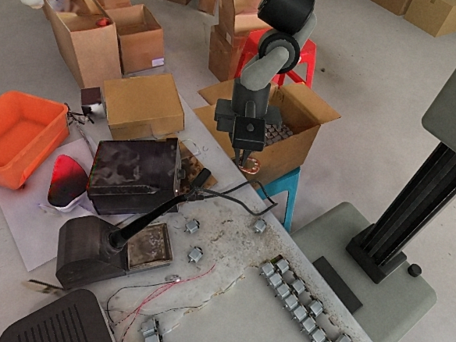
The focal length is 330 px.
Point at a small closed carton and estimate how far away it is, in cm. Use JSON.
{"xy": [146, 110], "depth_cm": 71.7}
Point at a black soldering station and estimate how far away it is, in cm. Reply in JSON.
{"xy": [157, 182], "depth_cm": 55.3}
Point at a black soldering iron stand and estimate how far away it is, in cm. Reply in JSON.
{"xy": [83, 234], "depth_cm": 47.8}
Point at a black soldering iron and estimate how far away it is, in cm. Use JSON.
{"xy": [128, 232], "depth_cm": 48.8}
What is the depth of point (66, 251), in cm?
46.2
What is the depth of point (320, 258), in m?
1.20
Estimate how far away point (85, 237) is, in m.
0.47
